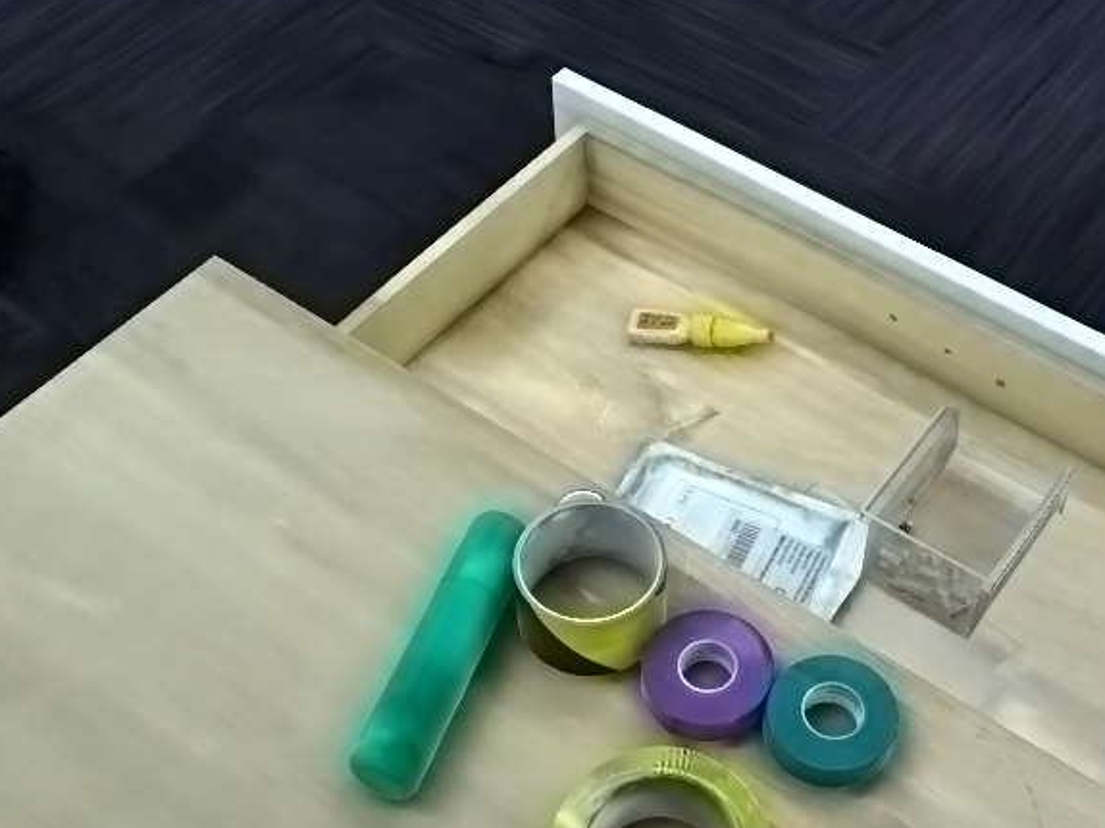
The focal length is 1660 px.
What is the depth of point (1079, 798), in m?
0.900
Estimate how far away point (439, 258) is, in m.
1.261
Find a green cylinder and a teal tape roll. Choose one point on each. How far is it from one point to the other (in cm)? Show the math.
Green cylinder: pixel (428, 705), depth ≈ 88.3 cm
Teal tape roll: pixel (819, 757), depth ≈ 88.8 cm
Difference in the image plane ≈ 21.0 cm
Depth difference = 88.8 − 88.3 = 0.5 cm
Straight-line distance = √(difference in the image plane² + depth difference²) = √(21.0² + 0.5²) = 21.0 cm
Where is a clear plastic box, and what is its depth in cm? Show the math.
Location: (961, 515)
Edge pixels: (893, 467), (1020, 562)
Span in the image = √((1020 − 893)² + (562 − 467)²) = 159 px
Real span ≈ 10.9 cm
Depth = focal length × real span / span in the image = 1660 × 10.9 / 159 = 113.8 cm
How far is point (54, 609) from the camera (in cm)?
95.6
